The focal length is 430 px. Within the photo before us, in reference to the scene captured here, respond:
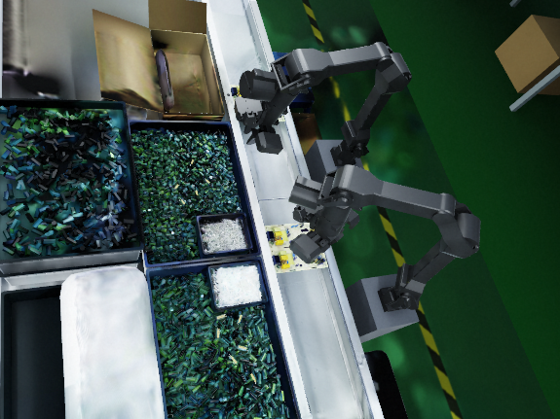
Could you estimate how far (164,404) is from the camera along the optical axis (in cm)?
82.8

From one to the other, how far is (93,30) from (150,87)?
32.9 cm

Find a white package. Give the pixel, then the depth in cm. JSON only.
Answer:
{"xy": [99, 324], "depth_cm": 81.5}

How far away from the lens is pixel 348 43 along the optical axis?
9.168 feet

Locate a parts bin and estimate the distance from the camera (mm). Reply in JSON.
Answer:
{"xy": [84, 197], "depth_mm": 884}

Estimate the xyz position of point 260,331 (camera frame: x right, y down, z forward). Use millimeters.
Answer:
(-45, 282, 998)

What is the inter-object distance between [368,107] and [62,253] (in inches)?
31.49

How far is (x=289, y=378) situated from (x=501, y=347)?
1604mm

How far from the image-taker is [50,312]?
0.901 meters

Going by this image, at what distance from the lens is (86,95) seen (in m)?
1.176

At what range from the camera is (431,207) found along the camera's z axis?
2.663 ft

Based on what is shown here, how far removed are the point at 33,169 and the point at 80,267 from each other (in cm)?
22.5

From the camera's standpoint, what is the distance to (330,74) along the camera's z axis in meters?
0.939

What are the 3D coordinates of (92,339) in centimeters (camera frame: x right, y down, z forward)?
(-35.3, 24.5, 80.0)

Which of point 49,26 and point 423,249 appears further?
point 423,249

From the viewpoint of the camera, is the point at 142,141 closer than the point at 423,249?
Yes

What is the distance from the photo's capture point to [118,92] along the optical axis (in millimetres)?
1086

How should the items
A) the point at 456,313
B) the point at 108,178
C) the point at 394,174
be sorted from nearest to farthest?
the point at 108,178, the point at 456,313, the point at 394,174

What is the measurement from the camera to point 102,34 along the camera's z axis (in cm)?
114.8
